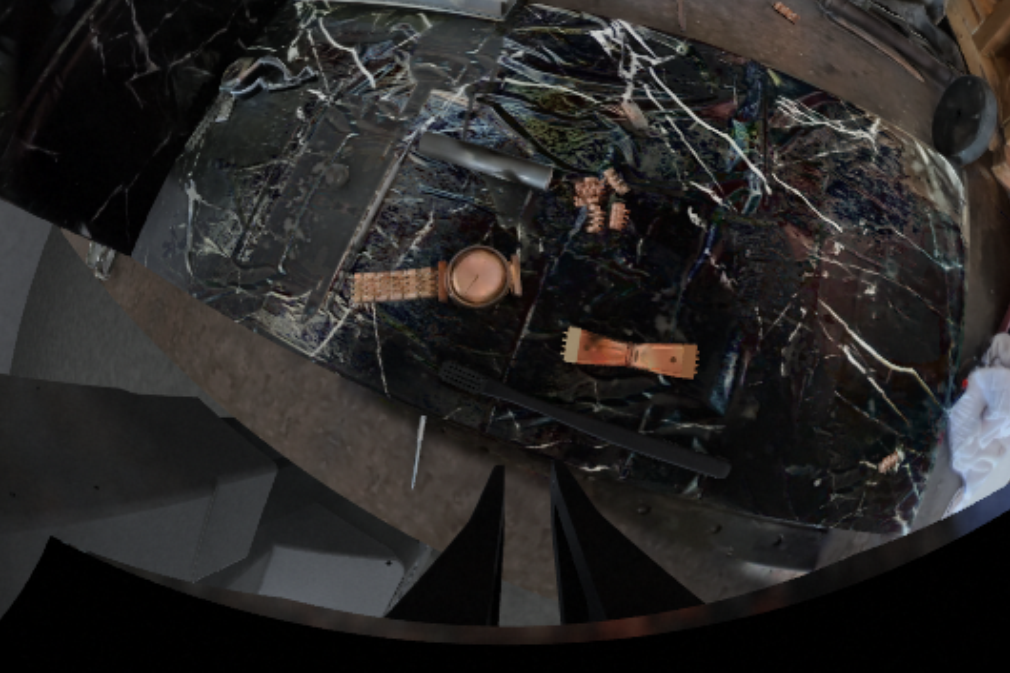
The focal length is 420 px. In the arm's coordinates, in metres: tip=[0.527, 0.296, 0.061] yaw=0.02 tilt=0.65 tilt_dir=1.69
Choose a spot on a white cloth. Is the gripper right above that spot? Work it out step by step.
White cloth: pixel (969, 403)
Going straight down, the gripper lands at: (533, 434)
Gap right in the picture: about 0.377 m
Gap up in the picture: about -0.024 m (measured in the arm's xy plane; from this camera angle, the point appears above the landing spot)
Picture right, in the arm's axes = (cos(yaw), sin(yaw)) = (cos(0.02), sin(0.02)) = (1.000, 0.020)
Picture up, in the arm's axes = (-sin(yaw), cos(yaw)) = (-0.020, 1.000)
Move = gap right * picture right + gap up * picture up = 0.377 * (1.000, 0.020) + (-0.024) * (-0.020, 1.000) = (0.377, -0.016) m
New position = tip + move = (0.527, 0.296) + (0.377, -0.016) = (0.904, 0.280) m
Length of the move = sqrt(0.377^2 + (-0.016)^2) = 0.377 m
Lined up (within 0.02 m)? 0.377 >= 0.02, so no
